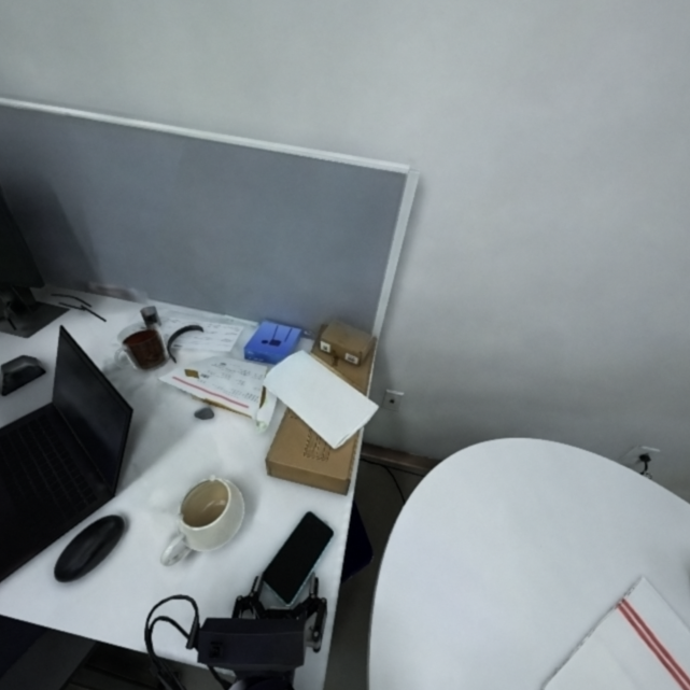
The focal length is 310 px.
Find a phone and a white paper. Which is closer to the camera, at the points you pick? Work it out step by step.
Phone: at (297, 560), depth ~ 56.4 cm
White paper: at (333, 411), depth ~ 70.1 cm
Comparison: 56.4 < 70.1
Answer: phone
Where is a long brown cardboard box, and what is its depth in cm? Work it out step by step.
Location: (311, 452)
Edge pixels: (273, 439), (353, 462)
Span in pixels = sqrt((353 - 273)**2 + (462 - 439)**2) = 83 px
Real span ~ 17.9 cm
Depth = focal length * real span / span in pixels = 310 * 17.9 / 83 = 66.9 cm
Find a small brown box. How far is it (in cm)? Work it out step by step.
Location: (341, 336)
Edge pixels: (324, 332), (368, 352)
Span in pixels = sqrt((368 - 324)**2 + (352 - 332)**2) = 48 px
Real span ~ 13.6 cm
Depth = focal length * real span / span in pixels = 310 * 13.6 / 48 = 87.8 cm
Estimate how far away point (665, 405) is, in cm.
96.9
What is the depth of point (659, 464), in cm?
115.7
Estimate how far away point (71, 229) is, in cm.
91.6
